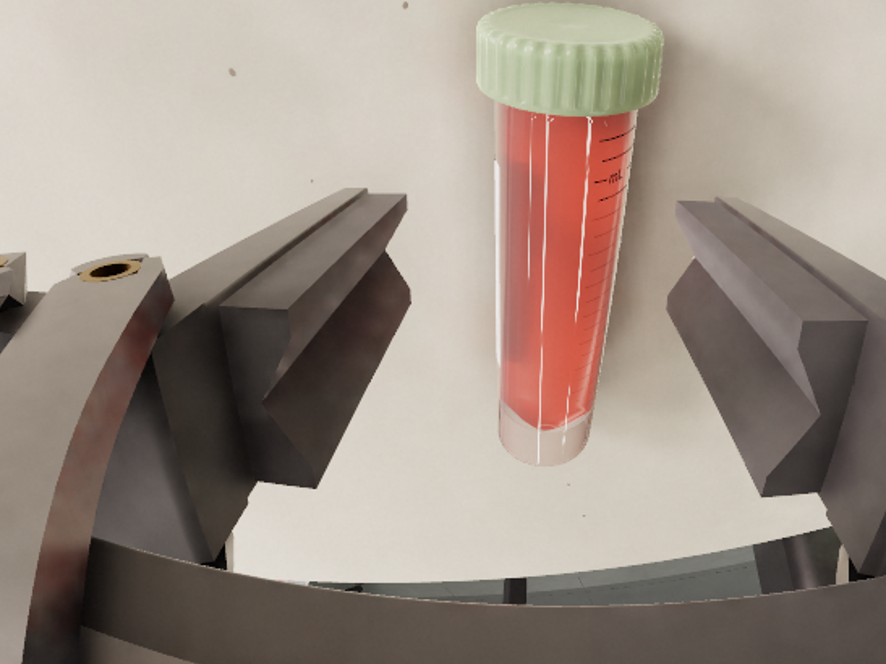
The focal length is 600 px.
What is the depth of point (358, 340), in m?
0.082
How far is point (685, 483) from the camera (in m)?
0.214
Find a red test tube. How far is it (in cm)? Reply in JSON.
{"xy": [580, 214], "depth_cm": 11.2}
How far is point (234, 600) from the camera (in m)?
0.020
